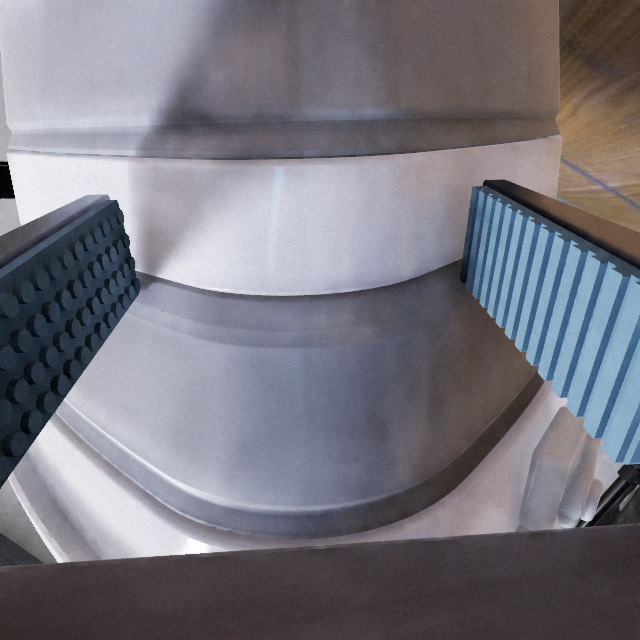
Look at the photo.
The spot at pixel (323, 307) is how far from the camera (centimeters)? Roughly 8.8 centimeters.
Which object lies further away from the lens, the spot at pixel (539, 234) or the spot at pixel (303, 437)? The spot at pixel (303, 437) is the farther one.
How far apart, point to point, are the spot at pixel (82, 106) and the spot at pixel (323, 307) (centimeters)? Straight line: 7.7 centimeters.
